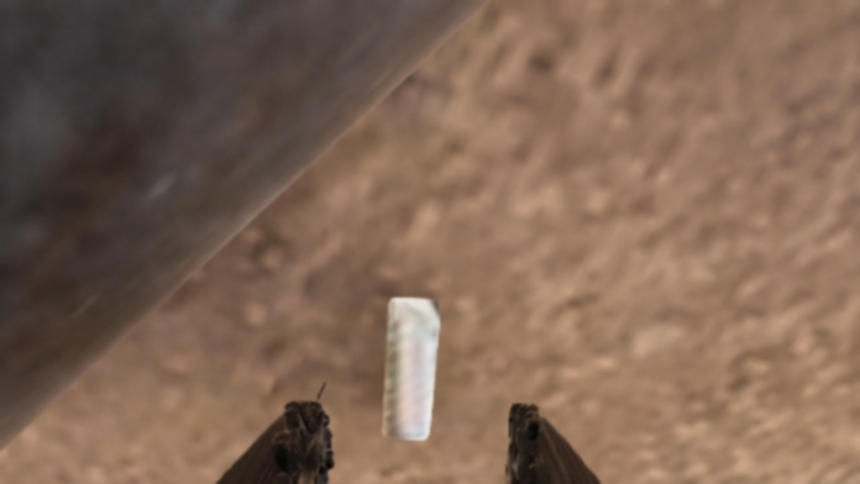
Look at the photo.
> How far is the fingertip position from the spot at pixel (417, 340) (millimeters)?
The gap is 14 mm.
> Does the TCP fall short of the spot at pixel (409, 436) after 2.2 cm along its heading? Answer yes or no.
no
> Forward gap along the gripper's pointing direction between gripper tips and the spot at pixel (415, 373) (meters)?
Around 0.010 m forward.
